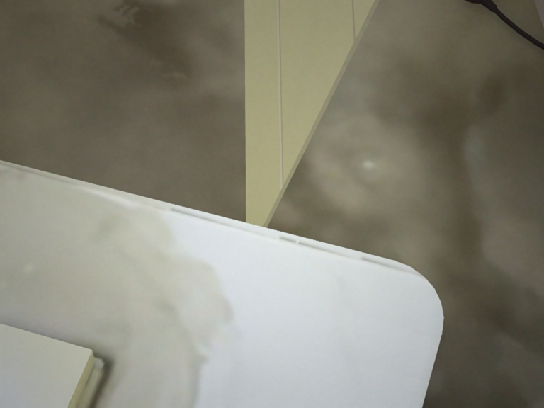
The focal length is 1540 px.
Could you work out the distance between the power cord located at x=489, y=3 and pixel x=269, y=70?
~34.5 inches

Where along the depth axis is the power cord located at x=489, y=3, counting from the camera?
~72.2 inches

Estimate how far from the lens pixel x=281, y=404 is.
~23.5 inches

